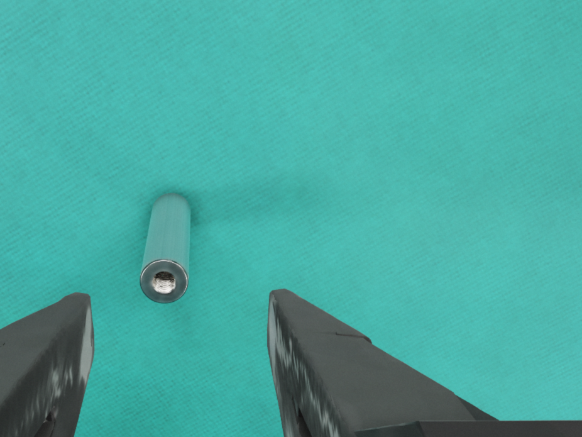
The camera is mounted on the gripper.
- How far forward must the end effector still travel before its fingertips come level with the metal cylinder in centimeters? Return JSON.
- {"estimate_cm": 7.2}
- Which direction, left or right, aligns the end effector with the point at (533,371)? Return JSON.
- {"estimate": "right"}
- Hey, is the hand aimed at the point at (223,407) to within about 4.4 centimeters? Return JSON.
- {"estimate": false}
- how far in front of the tool tip is the point at (533,371), along the approach
I need it in centimeters. Return JSON.
- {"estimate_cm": 10.0}
